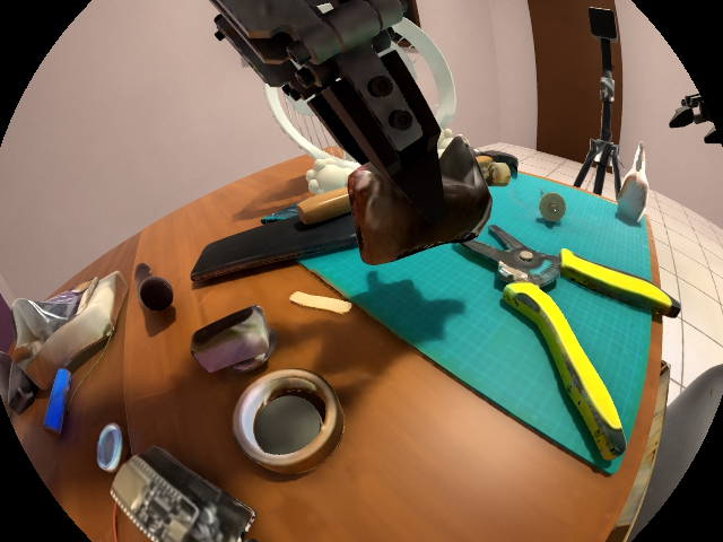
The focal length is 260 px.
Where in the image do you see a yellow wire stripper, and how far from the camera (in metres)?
[562, 343], 0.091 metres

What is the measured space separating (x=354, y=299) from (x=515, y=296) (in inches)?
3.61

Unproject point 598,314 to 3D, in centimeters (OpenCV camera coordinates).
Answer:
(13.7, 2.5, 10.7)

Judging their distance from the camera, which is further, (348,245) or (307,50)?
(348,245)

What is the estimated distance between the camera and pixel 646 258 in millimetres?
128

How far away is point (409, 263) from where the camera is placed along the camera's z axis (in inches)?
6.86

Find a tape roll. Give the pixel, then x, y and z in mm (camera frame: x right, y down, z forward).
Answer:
(298, 383), at (-28, 50, 107)

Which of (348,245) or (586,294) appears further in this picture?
(348,245)

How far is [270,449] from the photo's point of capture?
3.20 inches

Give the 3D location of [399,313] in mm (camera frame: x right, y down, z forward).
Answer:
(20, 23, 140)

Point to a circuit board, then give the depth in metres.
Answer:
[174, 488], 0.058 metres

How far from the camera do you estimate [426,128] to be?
0.202ft

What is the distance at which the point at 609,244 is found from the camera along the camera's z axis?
5.96 inches

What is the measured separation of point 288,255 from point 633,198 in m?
0.341

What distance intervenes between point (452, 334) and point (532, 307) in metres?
0.045

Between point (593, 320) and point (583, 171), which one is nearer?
point (593, 320)

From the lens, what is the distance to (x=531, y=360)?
100 mm

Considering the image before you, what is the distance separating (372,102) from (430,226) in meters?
0.054

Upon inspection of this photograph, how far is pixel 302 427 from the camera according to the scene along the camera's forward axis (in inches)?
3.49

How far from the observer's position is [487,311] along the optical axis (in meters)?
0.130
